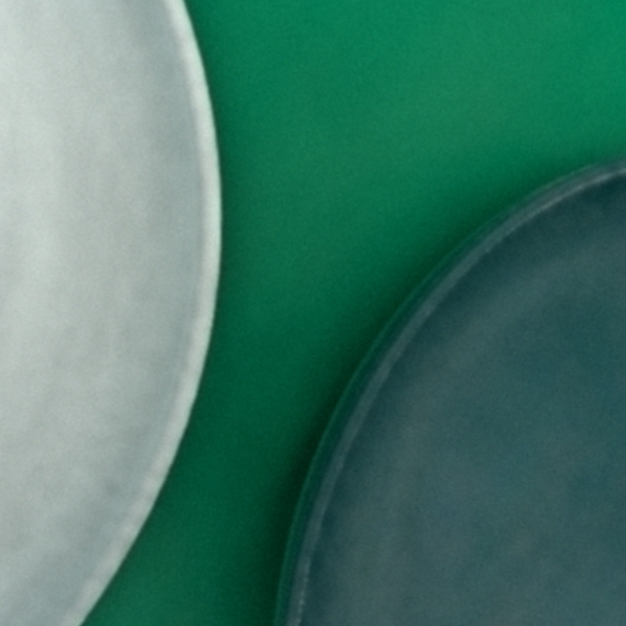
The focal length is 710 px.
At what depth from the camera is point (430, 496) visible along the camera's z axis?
0.167 metres

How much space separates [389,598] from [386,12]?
131mm

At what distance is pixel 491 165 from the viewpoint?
167mm

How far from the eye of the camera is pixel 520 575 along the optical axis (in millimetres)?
180

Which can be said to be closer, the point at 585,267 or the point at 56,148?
the point at 56,148

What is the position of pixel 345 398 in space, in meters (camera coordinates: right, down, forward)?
(0.006, 0.015, 0.132)

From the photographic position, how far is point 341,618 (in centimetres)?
15.9

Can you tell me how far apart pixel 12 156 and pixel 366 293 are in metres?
0.075

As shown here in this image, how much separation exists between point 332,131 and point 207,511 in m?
0.084

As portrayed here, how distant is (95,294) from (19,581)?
4.7cm

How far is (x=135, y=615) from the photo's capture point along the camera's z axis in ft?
0.504

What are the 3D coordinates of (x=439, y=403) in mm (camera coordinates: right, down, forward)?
(29, 21, 163)

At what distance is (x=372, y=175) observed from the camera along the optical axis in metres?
0.156

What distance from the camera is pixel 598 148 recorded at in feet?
0.581

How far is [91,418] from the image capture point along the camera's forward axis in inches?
5.06

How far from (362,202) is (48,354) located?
0.070 meters

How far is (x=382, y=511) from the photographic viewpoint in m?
0.162

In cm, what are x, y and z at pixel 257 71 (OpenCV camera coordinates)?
(-1.1, -5.0, 14.4)

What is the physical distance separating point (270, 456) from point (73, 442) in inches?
1.73
